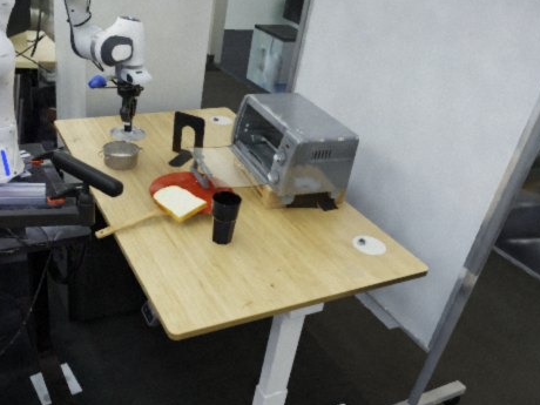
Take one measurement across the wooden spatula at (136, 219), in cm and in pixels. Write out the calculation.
True span ≈ 20.2 cm
Edges: (95, 234), (163, 211)
Span in pixels = √((163 - 95)² + (234 - 211)²) = 72 px
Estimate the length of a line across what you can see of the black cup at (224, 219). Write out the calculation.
True span ≈ 14.1 cm
Edges: (222, 244), (227, 191)
Span in pixels = √((227 - 222)² + (244 - 191)²) = 53 px
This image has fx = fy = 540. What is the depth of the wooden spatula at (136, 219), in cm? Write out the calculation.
Depth = focal length × true span / span in pixels = 540 × 20.2 / 72 = 151.5 cm
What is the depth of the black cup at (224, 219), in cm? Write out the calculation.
Depth = focal length × true span / span in pixels = 540 × 14.1 / 53 = 143.7 cm
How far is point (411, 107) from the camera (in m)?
1.68
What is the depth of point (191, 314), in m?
1.20
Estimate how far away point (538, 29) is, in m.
1.30
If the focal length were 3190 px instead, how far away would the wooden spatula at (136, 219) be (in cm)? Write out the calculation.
Depth = focal length × true span / span in pixels = 3190 × 20.2 / 72 = 895.0 cm
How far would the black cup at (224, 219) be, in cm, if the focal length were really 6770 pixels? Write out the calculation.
Depth = focal length × true span / span in pixels = 6770 × 14.1 / 53 = 1801.1 cm
